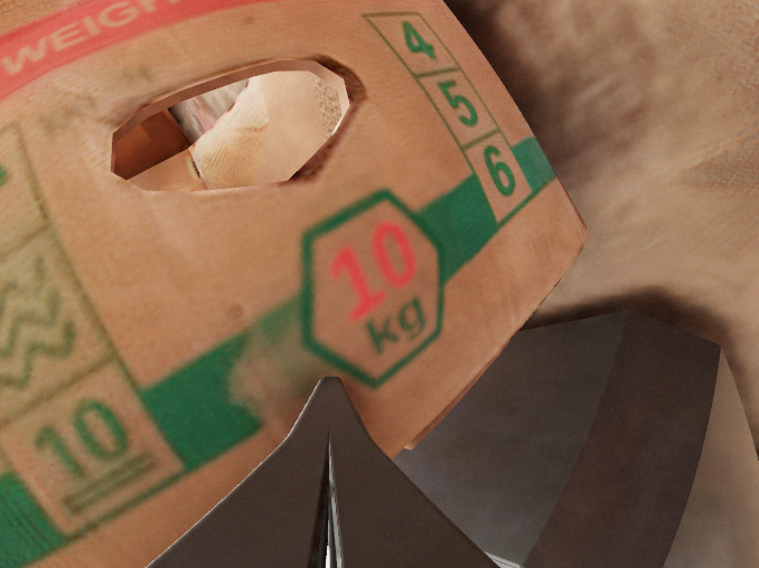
How far must I push the gripper forward so the fingertips line up with point (478, 102)? [centimetres]
Answer:
9.5 centimetres
Looking at the image, is point (478, 102) situated on the gripper's left or right?
Answer:
right
What's the remaining forward stroke to point (419, 22)? [centimetres]
Answer:
10.8 centimetres
quick one: wrist camera frame, up or down for the fingers to point at point (419, 22)
Answer:
up
How far forward must the end effector still travel before its fingertips come level with point (387, 3)? [centimetres]
Answer:
10.7 centimetres
by how far is point (478, 102) above or below the gripper axis in the wrist cam image
[centimetres]
Answer:
up by 6.5 centimetres
